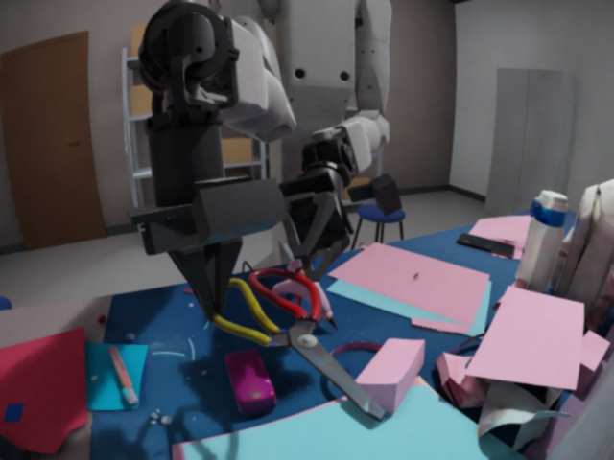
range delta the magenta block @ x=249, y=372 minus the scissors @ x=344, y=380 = 6.2 in
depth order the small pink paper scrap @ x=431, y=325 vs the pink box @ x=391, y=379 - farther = The small pink paper scrap
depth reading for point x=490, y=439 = 9.6 in
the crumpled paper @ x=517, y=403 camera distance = 9.9 in
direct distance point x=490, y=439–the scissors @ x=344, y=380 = 9.5 in
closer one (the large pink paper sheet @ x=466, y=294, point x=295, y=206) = Point x=295, y=206
